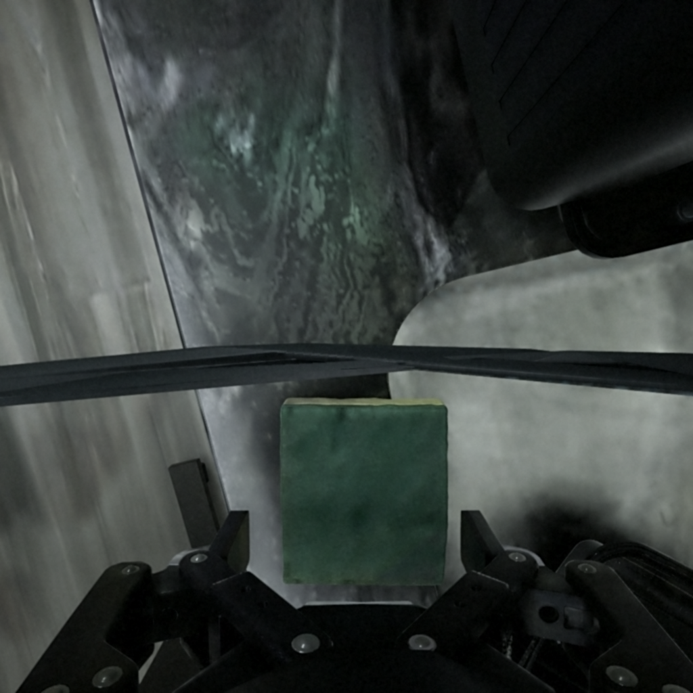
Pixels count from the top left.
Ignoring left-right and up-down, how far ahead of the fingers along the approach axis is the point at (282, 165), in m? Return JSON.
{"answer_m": 0.011}

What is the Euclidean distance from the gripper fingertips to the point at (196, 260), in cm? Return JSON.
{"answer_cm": 13.3}

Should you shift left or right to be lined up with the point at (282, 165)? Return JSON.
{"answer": "left"}

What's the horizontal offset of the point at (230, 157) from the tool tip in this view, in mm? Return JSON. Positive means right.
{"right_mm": -54}

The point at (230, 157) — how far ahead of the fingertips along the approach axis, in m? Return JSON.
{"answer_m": 0.011}

